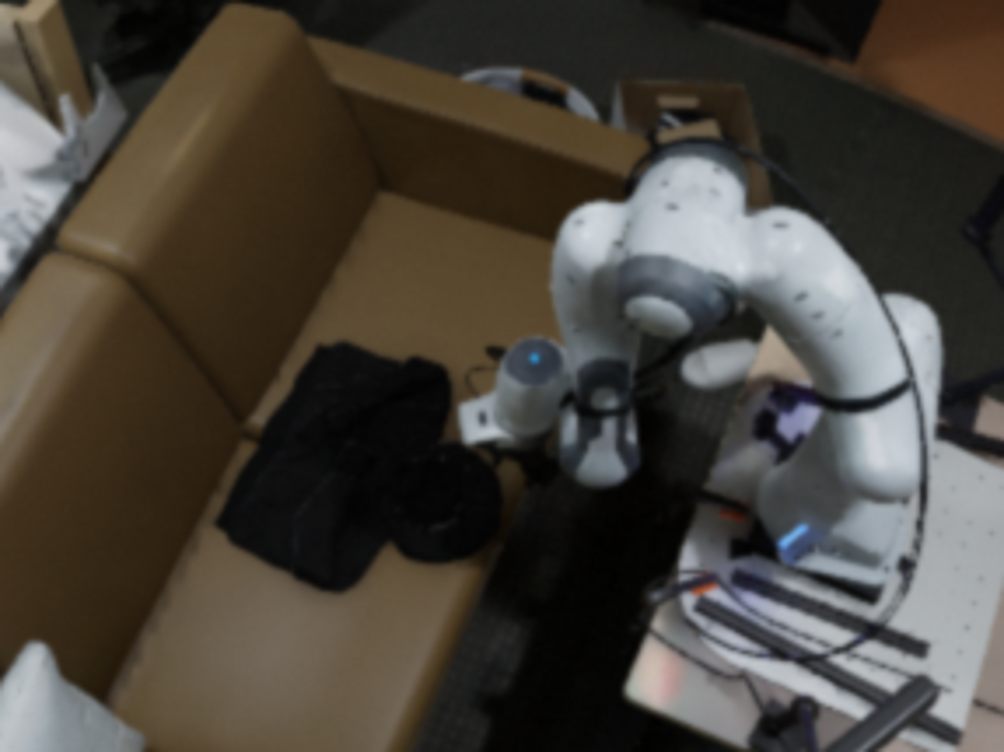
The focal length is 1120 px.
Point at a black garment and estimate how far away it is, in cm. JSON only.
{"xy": [344, 410], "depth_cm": 191.6}
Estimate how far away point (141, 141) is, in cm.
169.2
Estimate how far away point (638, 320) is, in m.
1.05
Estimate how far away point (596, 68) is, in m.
2.85
